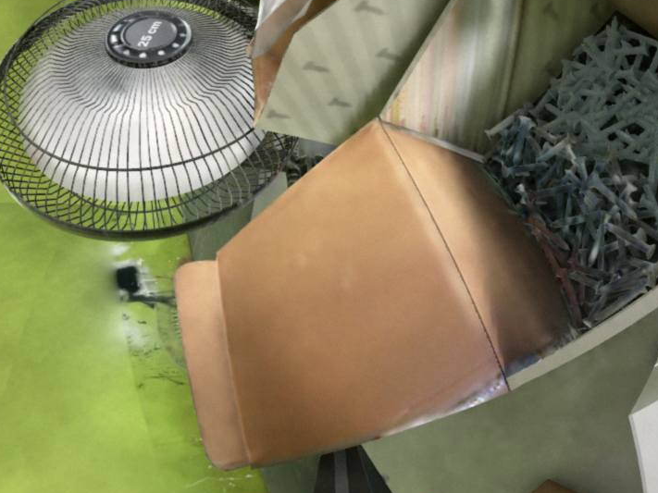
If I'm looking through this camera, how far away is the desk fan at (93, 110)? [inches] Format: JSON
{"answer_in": 8.7}
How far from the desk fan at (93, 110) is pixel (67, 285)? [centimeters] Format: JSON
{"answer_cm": 106.3}
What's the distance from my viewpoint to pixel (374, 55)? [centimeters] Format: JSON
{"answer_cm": 14.1}
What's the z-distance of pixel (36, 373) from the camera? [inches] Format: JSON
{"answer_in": 24.7}
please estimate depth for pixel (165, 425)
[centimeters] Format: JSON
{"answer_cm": 66.1}
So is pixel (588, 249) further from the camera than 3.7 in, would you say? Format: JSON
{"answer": true}
